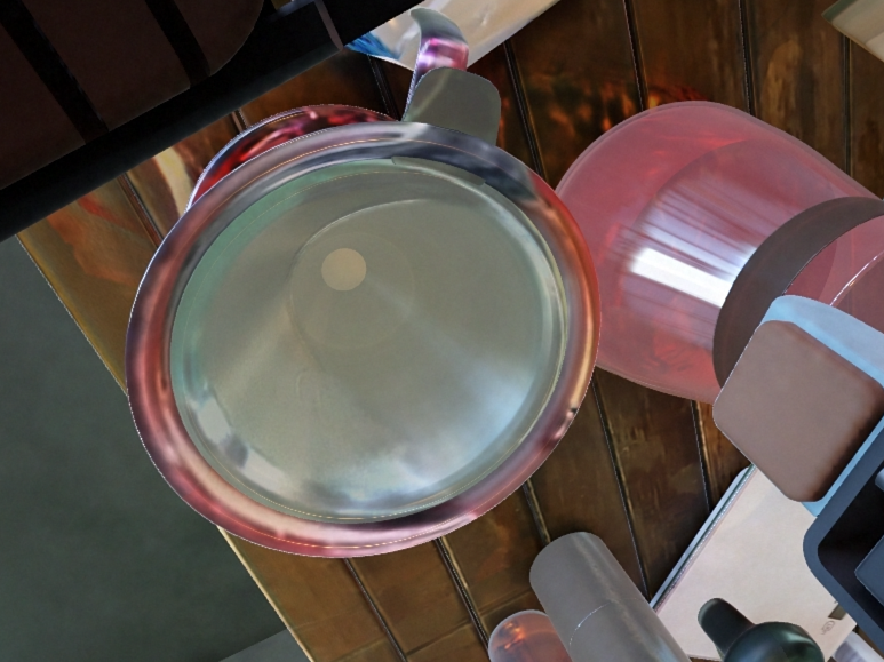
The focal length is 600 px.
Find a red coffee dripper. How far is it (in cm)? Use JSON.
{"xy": [190, 475], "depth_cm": 14.6}
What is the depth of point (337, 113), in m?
0.21
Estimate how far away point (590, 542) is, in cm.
33.2
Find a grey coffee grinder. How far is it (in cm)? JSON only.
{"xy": [588, 619], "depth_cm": 29.3}
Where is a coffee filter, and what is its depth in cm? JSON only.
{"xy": [422, 376], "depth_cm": 19.3}
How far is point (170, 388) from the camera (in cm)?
14.2
